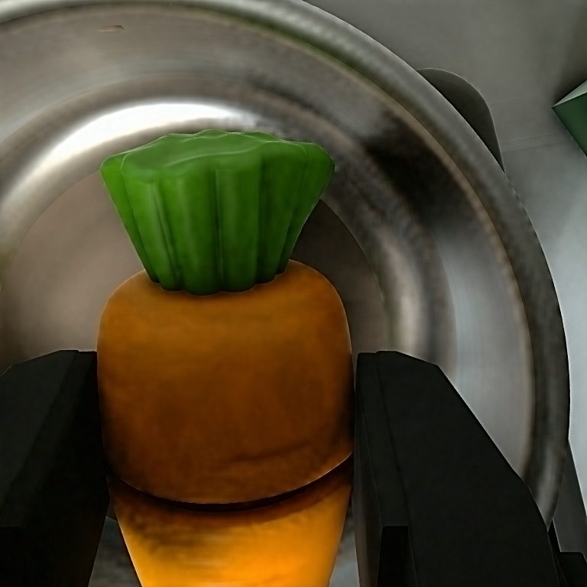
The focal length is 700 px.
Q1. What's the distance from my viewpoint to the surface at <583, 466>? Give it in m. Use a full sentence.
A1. Measured from the camera, the surface at <583, 466> is 0.157 metres away.

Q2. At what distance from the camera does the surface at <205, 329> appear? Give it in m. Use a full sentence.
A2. The image puts the surface at <205, 329> at a depth of 0.084 metres.

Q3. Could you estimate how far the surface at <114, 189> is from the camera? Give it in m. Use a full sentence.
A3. Along the camera's viewing axis, the surface at <114, 189> is 0.089 metres out.

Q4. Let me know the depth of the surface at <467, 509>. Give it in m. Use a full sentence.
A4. In camera coordinates, the surface at <467, 509> has a depth of 0.072 metres.

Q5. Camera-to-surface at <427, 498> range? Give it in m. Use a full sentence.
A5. Looking through the camera, the surface at <427, 498> is about 0.073 metres away.

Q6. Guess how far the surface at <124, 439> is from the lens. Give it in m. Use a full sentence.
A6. From the viewpoint of this photo, the surface at <124, 439> is 0.090 metres away.

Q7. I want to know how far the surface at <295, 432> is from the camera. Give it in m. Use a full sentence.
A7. Seen from the camera, the surface at <295, 432> lies at a depth of 0.088 metres.

